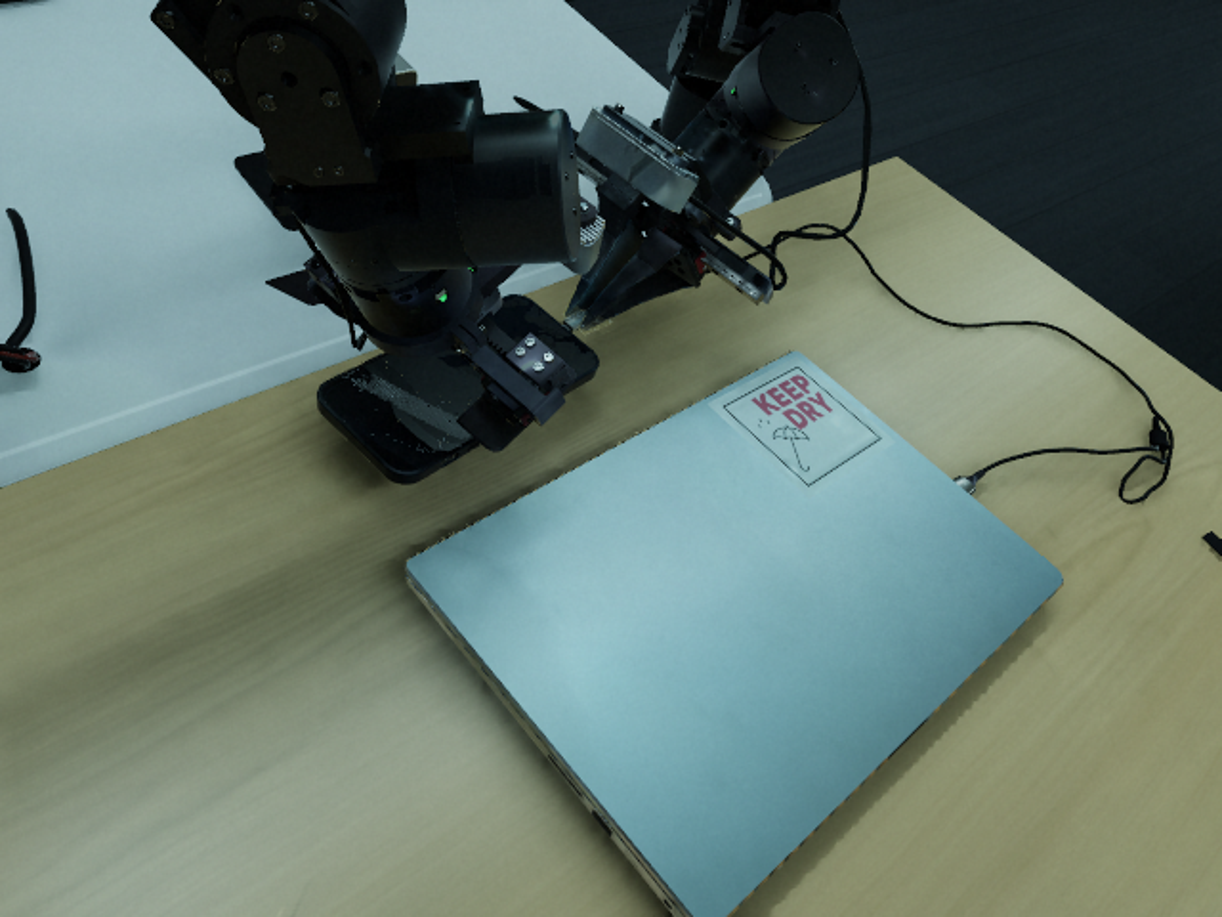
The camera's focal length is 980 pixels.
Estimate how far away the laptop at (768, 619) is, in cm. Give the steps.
True span ~ 22.6 cm
Endpoints: (626, 441), (883, 762)
Span in the image = sqrt((883 - 626)**2 + (762 - 441)**2) = 411 px
Depth = focal length * true span / span in the image = 980 * 22.6 / 411 = 53.9 cm
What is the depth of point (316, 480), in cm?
54.8
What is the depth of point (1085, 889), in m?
0.487
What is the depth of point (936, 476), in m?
0.623
